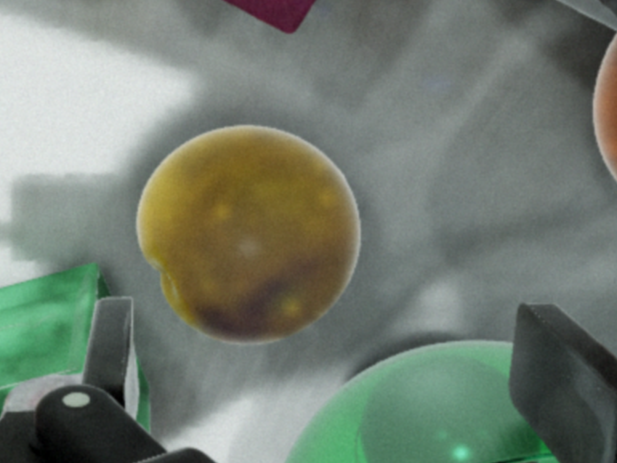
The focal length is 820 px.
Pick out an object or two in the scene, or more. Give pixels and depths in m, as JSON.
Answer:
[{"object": "small round fruit", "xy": [239, 225], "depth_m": 0.197}]

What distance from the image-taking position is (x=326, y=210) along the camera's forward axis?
0.680 ft

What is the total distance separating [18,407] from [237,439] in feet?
0.614

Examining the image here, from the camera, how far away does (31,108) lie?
223 millimetres

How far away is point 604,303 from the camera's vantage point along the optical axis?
0.295 m

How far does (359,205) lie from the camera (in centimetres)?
25.9

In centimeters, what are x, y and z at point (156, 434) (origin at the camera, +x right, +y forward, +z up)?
(-5.6, 29.5, -7.3)

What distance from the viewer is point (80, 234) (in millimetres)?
248

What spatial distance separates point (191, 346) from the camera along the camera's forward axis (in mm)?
277

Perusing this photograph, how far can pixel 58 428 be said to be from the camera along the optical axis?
108mm

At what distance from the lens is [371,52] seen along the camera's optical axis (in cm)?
23.4

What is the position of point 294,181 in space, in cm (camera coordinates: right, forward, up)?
(-0.4, 20.4, 1.2)
